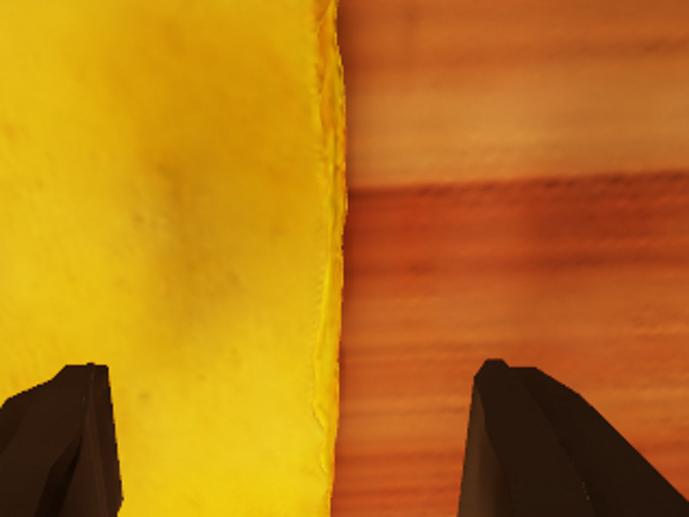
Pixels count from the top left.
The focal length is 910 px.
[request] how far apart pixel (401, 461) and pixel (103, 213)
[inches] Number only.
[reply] 2.4
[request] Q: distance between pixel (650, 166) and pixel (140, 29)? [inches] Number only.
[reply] 2.7
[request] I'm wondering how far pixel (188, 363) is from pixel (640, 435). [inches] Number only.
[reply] 2.8
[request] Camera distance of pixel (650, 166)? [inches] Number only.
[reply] 4.9
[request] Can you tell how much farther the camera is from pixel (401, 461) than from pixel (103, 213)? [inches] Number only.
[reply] 1.1
